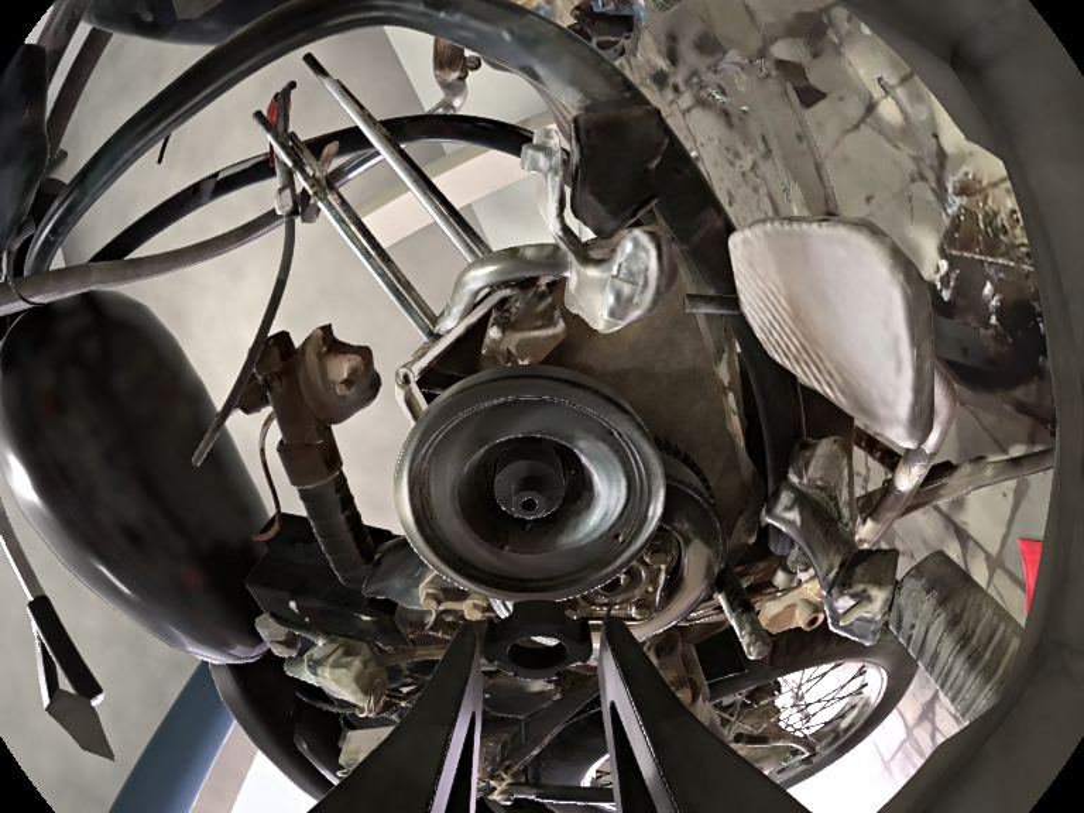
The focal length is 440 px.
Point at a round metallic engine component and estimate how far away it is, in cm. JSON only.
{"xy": [507, 425], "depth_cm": 15.6}
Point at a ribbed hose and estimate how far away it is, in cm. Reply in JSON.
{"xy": [354, 556], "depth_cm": 29.3}
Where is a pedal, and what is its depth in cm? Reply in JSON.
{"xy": [850, 301], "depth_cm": 5.5}
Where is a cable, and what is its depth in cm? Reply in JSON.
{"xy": [239, 388], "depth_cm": 22.6}
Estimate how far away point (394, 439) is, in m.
1.704
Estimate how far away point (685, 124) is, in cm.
64.6
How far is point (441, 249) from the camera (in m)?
1.475
